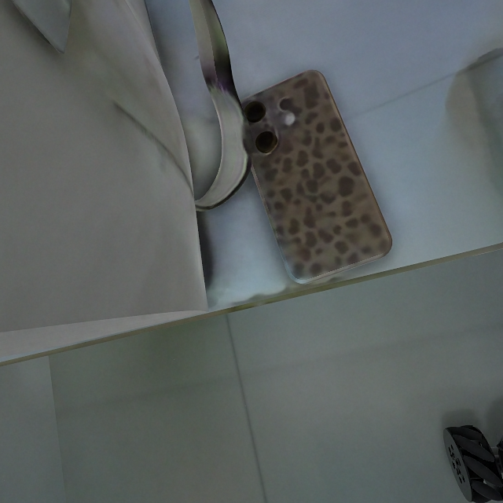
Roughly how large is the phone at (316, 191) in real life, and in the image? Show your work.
Physical span ≈ 15.0 cm
Endpoints: (278, 82), (345, 271)
Span in the image = √((345 - 278)² + (271 - 82)²) = 201 px
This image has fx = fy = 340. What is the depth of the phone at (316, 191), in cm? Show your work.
Distance = focal length × physical span / span in the image = 340 × 15.0 / 201 = 25.4 cm
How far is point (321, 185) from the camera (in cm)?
24.5
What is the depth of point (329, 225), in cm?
24.0
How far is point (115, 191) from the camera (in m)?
0.118
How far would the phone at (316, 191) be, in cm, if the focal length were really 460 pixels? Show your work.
Distance = focal length × physical span / span in the image = 460 × 15.0 / 201 = 34.3 cm
